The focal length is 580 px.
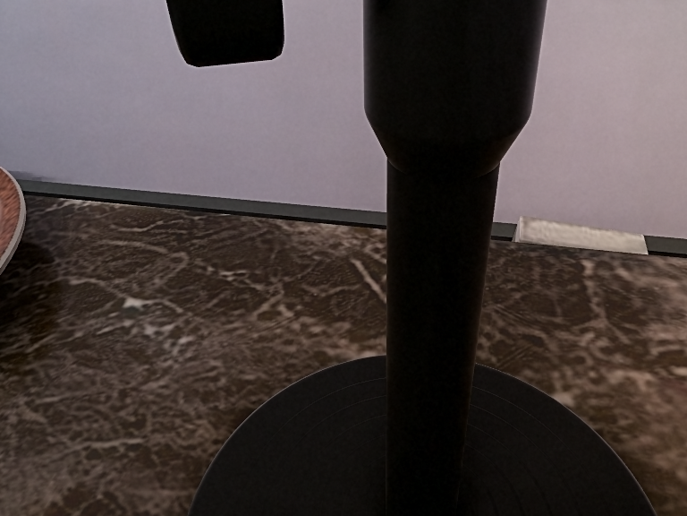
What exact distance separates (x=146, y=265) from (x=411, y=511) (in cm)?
16.9

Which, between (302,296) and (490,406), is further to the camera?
(302,296)

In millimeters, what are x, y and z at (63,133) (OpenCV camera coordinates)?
(-154, -69, 321)

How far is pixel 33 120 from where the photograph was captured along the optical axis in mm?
320

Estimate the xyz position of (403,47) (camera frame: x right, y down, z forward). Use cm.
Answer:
(0.7, -2.4, 6.5)

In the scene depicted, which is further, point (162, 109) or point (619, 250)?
point (162, 109)

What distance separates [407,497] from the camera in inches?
4.65

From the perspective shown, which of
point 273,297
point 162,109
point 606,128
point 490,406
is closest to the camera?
point 490,406

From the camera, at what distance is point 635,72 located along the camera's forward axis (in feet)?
0.768

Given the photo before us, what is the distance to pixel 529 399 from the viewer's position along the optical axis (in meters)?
0.163

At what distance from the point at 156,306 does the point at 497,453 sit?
0.142 metres

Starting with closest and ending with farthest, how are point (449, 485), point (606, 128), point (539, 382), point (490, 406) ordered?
point (449, 485), point (490, 406), point (539, 382), point (606, 128)

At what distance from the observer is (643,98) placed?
0.240 metres

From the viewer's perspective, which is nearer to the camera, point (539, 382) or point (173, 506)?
point (173, 506)

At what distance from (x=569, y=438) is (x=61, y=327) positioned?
18.1 centimetres

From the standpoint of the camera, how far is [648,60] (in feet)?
0.756

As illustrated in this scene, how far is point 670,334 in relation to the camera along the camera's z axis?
0.205 m

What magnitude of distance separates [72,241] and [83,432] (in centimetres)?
11.3

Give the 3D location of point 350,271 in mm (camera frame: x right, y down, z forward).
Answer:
(3, 6, 240)

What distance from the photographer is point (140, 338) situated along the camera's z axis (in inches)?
8.44

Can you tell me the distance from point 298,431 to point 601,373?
10.4cm

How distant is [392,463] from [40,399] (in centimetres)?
13.4

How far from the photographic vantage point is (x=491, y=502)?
0.135 m
